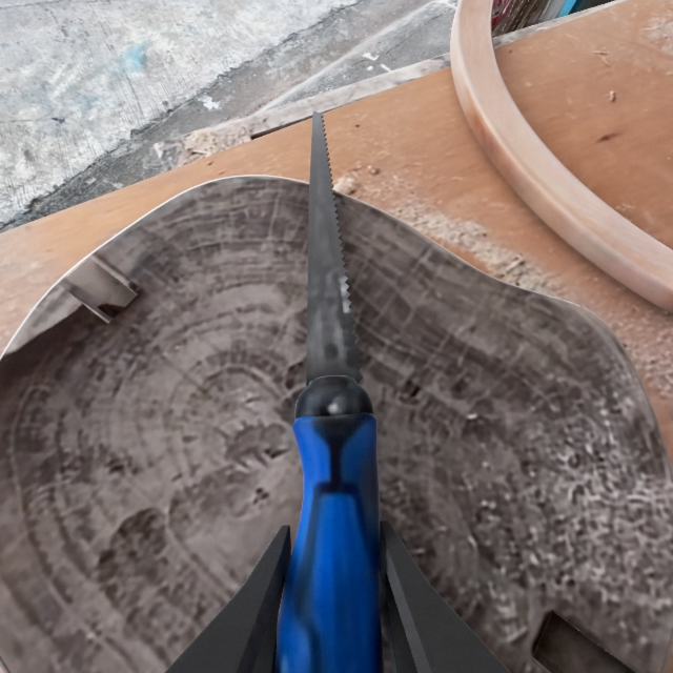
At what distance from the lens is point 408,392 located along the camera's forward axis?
0.152m

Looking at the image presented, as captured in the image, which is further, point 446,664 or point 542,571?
point 542,571

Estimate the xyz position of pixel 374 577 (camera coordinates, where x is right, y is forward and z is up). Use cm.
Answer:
(1.2, 10.2, -7.5)

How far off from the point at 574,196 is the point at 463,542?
250 millimetres

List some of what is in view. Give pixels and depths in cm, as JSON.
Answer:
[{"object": "blue handled hand saw", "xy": [348, 597], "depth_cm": 9.7}]

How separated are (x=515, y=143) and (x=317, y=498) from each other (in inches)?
11.62

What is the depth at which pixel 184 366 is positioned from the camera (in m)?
0.153

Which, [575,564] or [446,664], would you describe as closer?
[446,664]

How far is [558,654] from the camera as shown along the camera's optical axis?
13.2 cm

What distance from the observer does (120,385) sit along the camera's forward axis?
149mm

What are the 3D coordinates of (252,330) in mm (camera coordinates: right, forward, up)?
(-40, 159, 3)

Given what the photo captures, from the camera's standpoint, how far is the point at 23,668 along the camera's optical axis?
118 mm

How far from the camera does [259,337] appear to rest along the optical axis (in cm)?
15.8

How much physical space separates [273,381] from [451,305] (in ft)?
0.313

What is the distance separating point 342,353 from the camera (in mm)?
135

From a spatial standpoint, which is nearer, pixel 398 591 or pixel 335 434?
pixel 398 591

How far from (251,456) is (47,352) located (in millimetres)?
108

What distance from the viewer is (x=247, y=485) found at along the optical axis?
0.138 meters
